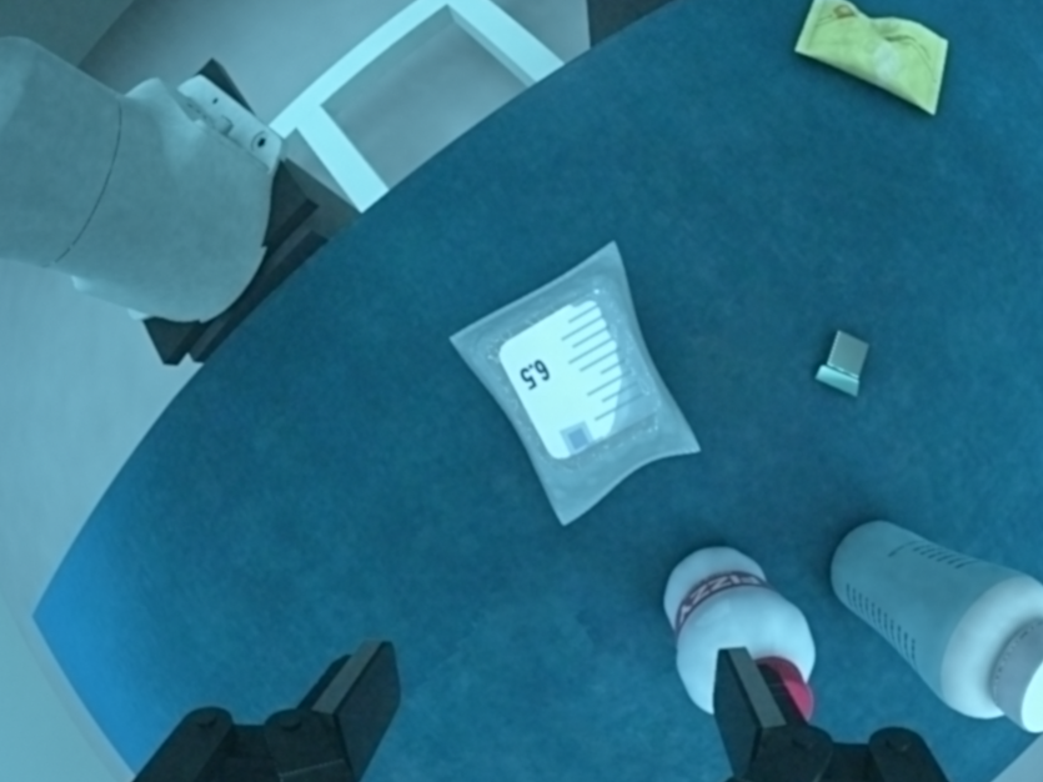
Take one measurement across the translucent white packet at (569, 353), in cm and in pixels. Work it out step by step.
Actual span ≈ 11.6 cm
Endpoints: (533, 292), (636, 468)
Span in pixels = √((636 − 533)² + (468 − 292)²) = 204 px
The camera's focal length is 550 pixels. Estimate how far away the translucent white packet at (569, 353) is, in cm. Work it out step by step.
Depth = focal length × actual span ÷ span in pixels = 550 × 11.6 ÷ 204 = 31.3 cm
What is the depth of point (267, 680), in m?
0.333
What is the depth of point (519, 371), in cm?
29.5
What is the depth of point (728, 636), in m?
0.205
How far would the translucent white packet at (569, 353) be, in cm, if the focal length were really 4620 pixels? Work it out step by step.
Depth = focal length × actual span ÷ span in pixels = 4620 × 11.6 ÷ 204 = 262.7 cm
